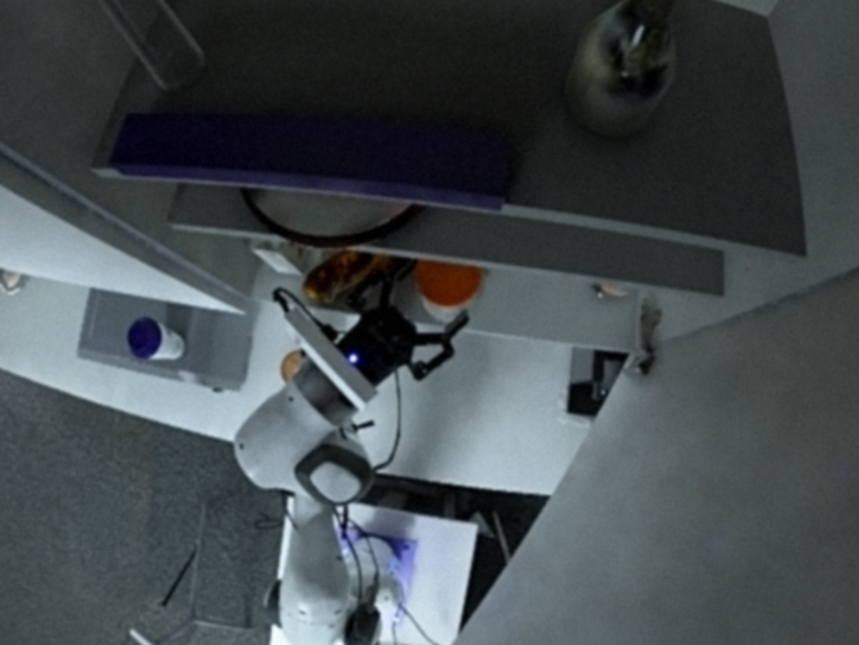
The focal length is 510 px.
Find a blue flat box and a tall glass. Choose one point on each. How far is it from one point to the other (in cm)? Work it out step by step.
Blue flat box: at (262, 149), depth ≈ 31.4 cm
Tall glass: at (140, 10), depth ≈ 27.3 cm
Offset across the image ≈ 13.1 cm
Depth offset = 31.4 − 27.3 = 4.1 cm
Straight-line distance = √(offset across the image² + depth offset²) = √(13.1² + 4.1²) = 13.7 cm
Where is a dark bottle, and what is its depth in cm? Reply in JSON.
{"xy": [638, 66], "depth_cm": 26.2}
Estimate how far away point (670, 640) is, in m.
0.232
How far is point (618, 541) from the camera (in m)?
0.392
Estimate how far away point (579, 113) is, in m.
0.326
